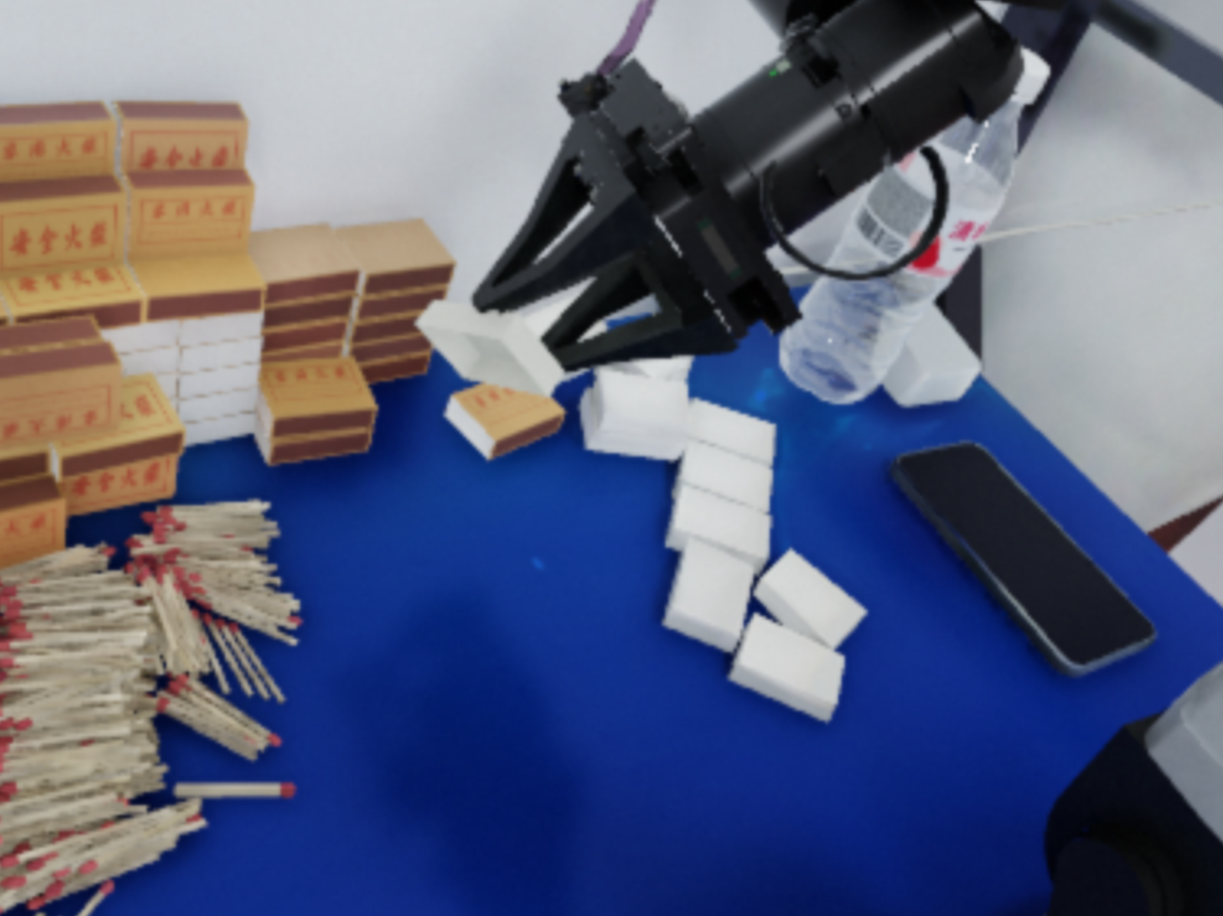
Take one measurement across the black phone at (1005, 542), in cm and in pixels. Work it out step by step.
Physical size ≈ 16.1 cm
Endpoints: (918, 450), (1118, 660)
Size in pixels = √((1118 − 918)² + (660 − 450)²) = 290 px
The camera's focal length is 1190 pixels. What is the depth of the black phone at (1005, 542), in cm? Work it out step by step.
Depth = focal length × physical size ÷ size in pixels = 1190 × 16.1 ÷ 290 = 66.1 cm
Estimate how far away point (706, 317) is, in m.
0.445
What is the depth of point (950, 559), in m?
0.667
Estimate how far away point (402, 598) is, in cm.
52.4
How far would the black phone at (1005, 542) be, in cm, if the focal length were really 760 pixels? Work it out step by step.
Depth = focal length × physical size ÷ size in pixels = 760 × 16.1 ÷ 290 = 42.2 cm
